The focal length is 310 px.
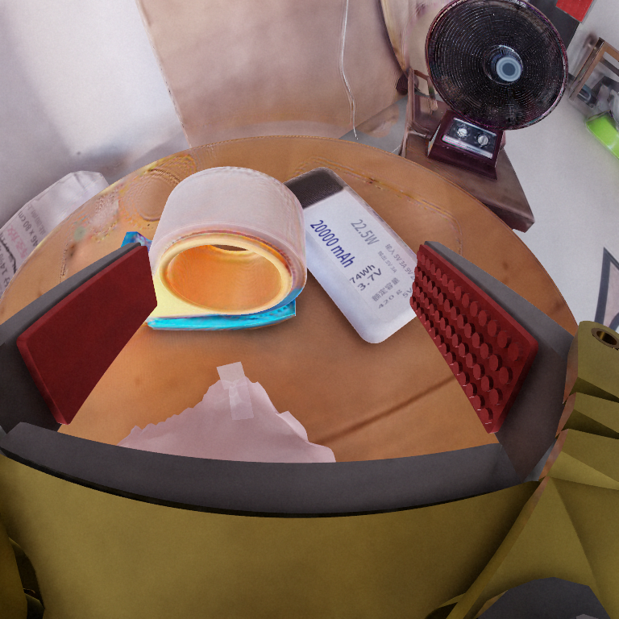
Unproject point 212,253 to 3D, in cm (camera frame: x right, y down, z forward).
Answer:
(-7.0, -4.0, 21.3)

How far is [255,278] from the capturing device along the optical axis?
20.9 cm

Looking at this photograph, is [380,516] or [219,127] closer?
[380,516]

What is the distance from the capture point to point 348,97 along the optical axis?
3.250ft

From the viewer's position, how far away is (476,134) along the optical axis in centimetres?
52.9

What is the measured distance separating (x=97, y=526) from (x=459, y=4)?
2.333 feet

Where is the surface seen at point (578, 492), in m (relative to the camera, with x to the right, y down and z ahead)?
(0.020, 0.014, 0.014)

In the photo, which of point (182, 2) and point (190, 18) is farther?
point (190, 18)

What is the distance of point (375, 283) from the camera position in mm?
205

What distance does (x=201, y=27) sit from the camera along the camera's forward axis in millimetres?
446

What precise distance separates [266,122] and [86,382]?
3.052ft

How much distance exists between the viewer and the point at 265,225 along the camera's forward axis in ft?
0.478

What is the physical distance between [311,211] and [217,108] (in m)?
0.635

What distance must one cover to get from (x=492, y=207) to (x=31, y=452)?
0.706 m

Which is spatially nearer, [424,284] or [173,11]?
[424,284]

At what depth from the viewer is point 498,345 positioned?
0.164 ft

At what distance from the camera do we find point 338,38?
29.12 inches

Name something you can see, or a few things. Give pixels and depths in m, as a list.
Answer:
- black electric fan [464,64]: 0.411 m
- tape dispenser [205,276]: 0.204 m
